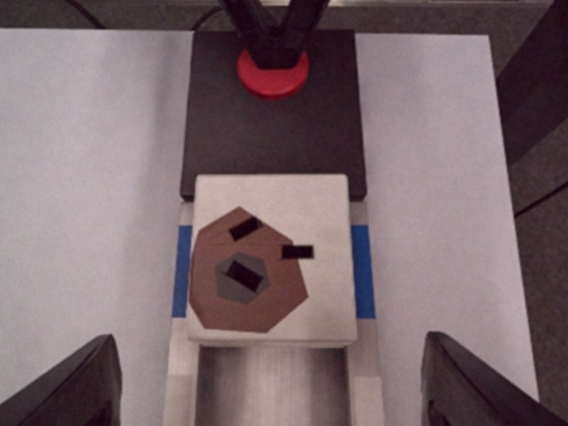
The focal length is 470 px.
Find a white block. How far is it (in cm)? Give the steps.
Pixel: (285, 289)
Edge pixels: (270, 174), (270, 347)
Size in the image = 347 − 174 = 173 px
Physical size ≈ 4.7 cm
Distance = focal length × physical size / size in the image = 470 × 4.7 / 173 = 12.8 cm
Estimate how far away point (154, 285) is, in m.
0.18
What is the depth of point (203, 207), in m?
0.13
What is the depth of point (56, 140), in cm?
20.3
